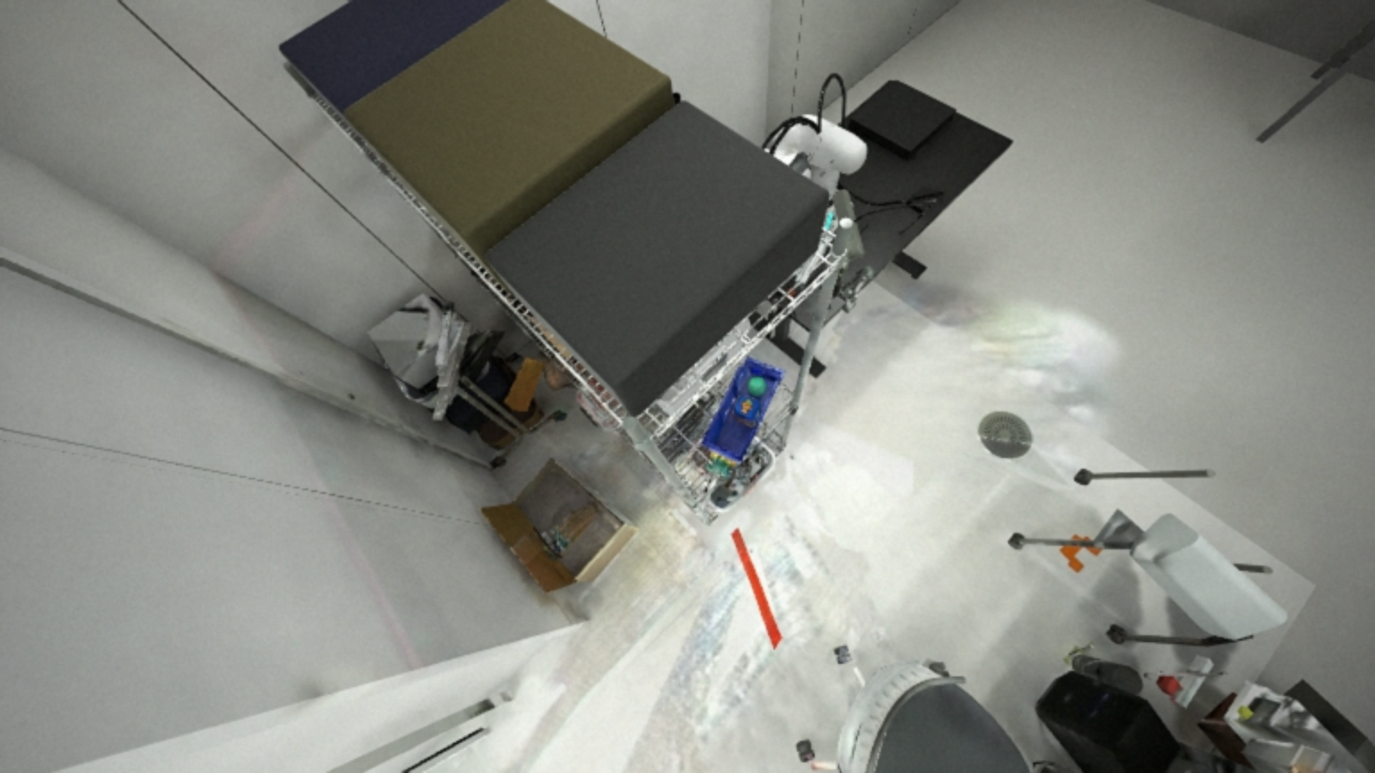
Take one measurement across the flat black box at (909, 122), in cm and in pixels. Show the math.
True size ≈ 30.7 cm
Edges: (870, 101), (932, 135)
Size in pixels = √((932 − 870)² + (135 − 101)²) = 71 px
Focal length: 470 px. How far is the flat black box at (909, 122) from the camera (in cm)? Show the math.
Depth = focal length × true size ÷ size in pixels = 470 × 30.7 ÷ 71 = 203.2 cm
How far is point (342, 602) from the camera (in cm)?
95.3
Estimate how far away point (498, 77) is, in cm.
88.6
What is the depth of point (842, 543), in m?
2.12
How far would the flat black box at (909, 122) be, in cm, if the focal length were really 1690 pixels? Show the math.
Depth = focal length × true size ÷ size in pixels = 1690 × 30.7 ÷ 71 = 730.7 cm
